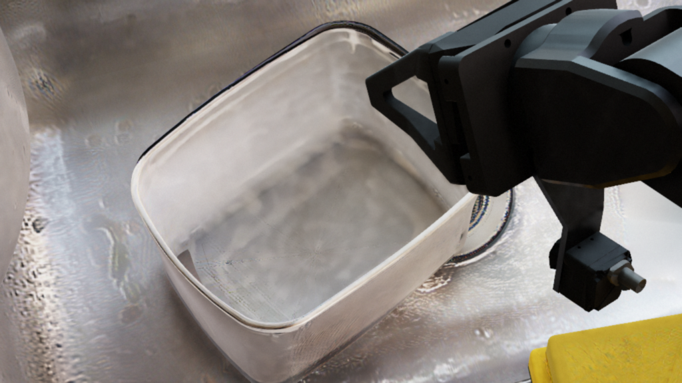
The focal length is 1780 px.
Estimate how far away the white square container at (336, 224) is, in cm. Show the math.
Actual size ≈ 16.0 cm
Edge pixels: (229, 84), (391, 311)
Size in the image = √((391 − 229)² + (311 − 84)²) = 279 px
Depth = focal length × actual size ÷ size in the image = 1780 × 16.0 ÷ 279 = 102.1 cm
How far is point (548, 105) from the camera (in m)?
0.74
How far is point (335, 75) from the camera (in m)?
1.03
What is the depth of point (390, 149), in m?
1.09
